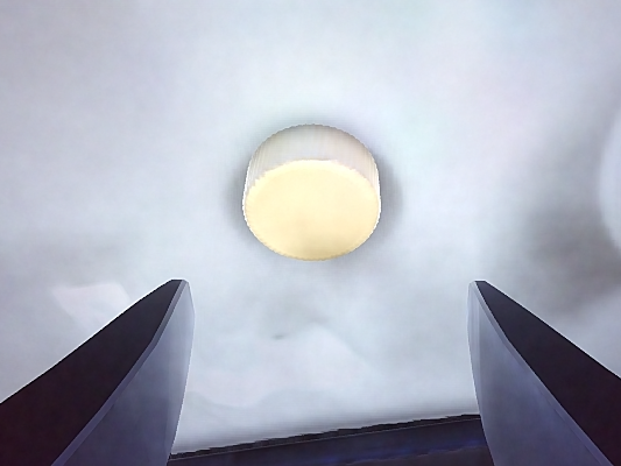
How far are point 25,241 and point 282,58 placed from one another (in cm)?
8.4

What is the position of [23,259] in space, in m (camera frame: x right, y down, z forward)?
(-0.074, 0.007, 0.171)

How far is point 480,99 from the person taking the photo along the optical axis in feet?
0.444

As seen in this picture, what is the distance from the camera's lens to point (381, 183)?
151 millimetres

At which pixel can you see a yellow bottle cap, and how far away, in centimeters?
[288, 191], 13.7 centimeters

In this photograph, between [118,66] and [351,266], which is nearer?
[118,66]

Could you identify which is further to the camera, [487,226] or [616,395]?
[487,226]

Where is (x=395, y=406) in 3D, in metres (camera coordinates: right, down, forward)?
(0.028, 0.056, 0.212)

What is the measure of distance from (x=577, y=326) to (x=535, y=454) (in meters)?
0.112

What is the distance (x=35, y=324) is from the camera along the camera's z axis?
7.41 inches

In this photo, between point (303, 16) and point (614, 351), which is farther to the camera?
point (614, 351)

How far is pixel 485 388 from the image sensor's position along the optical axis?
0.322 feet

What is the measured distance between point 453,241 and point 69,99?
95 millimetres

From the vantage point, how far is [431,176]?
149 mm

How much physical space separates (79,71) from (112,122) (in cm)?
1.3

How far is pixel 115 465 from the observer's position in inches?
3.10

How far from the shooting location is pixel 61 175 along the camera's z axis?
0.500ft

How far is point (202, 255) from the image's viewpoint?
0.168 metres
